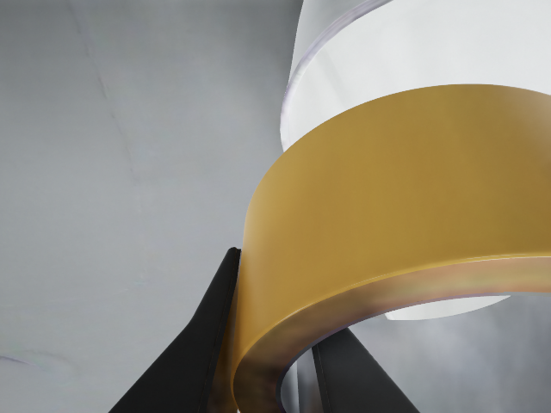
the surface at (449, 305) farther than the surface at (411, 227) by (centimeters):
20.2
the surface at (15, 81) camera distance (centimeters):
23.5
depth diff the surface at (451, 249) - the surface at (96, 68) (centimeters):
-17.0
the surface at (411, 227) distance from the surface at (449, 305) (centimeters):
22.4
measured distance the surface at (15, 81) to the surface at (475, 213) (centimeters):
24.1
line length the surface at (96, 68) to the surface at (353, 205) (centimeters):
19.9
